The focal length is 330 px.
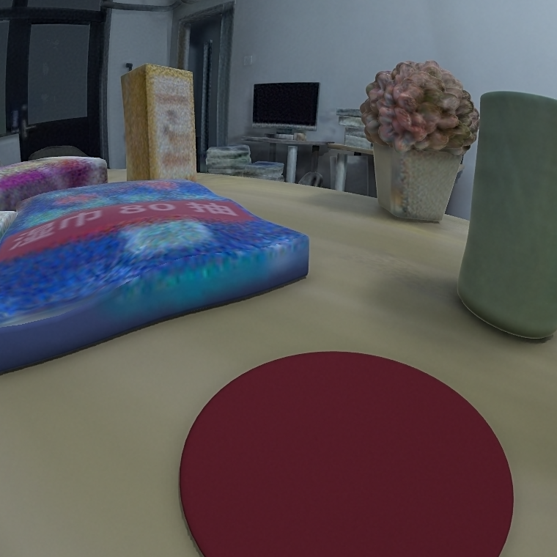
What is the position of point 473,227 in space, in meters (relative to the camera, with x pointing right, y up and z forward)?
(0.096, 0.027, 0.144)

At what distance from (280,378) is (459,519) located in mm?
68

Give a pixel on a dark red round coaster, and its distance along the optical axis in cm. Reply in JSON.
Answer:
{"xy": [294, 473], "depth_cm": 7.1}

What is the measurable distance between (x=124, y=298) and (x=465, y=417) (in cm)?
12.7

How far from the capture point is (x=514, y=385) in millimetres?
102

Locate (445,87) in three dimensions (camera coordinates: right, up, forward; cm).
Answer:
(15.5, 18.5, 25.5)

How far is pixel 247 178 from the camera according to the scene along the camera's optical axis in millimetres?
492

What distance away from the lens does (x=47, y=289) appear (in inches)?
4.61

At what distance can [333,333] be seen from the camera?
0.432ft

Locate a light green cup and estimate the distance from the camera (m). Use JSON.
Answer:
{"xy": [508, 254], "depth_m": 0.123}

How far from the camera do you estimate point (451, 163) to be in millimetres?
292

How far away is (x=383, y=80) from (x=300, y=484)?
1.086 ft

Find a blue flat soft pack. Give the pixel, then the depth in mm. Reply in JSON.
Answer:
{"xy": [131, 281], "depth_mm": 120}

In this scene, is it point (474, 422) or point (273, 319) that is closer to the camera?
point (474, 422)

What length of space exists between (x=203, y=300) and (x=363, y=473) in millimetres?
96

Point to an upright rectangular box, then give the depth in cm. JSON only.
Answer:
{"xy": [144, 97], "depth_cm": 32.6}

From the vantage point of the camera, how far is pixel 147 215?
0.163 meters

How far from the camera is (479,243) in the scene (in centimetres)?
13.9

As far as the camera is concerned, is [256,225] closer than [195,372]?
No

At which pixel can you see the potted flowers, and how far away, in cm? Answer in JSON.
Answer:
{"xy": [437, 116], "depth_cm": 25.2}

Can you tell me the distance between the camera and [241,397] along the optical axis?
9.4 centimetres

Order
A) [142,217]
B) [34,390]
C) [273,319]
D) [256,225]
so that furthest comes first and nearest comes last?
[256,225], [142,217], [273,319], [34,390]
